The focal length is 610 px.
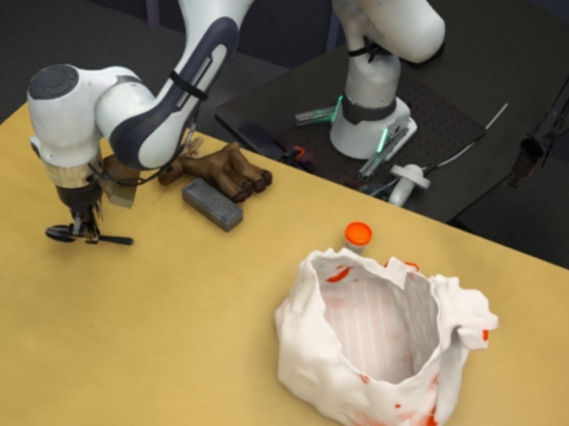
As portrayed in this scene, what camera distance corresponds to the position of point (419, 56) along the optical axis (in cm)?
116.8

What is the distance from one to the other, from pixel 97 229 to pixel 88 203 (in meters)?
0.122

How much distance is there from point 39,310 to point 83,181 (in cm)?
25.7

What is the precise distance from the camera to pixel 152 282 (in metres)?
1.103

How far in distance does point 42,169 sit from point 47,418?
1.731 feet

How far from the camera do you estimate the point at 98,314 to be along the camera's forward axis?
1.053 m

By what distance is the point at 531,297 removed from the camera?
3.771 feet

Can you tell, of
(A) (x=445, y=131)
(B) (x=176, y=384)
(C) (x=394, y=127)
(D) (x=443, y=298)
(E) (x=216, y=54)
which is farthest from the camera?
(A) (x=445, y=131)

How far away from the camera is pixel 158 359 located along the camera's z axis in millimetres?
1010

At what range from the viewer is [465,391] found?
1.017 m

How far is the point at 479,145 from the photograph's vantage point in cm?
151.7

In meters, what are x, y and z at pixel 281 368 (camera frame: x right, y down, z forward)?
(-0.004, 0.244, 0.960)

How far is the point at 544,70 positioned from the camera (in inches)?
68.10

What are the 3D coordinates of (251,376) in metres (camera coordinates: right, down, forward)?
(-0.054, 0.268, 1.004)

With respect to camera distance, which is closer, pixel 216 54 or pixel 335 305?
pixel 216 54

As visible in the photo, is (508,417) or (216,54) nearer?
(216,54)

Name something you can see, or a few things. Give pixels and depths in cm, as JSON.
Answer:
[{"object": "controller", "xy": [414, 175], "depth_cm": 132.0}, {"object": "brown plush moose", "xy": [223, 160], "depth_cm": 124.1}, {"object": "dark grey rectangular block", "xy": [226, 213], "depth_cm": 118.3}]

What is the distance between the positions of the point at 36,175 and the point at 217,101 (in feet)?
5.860
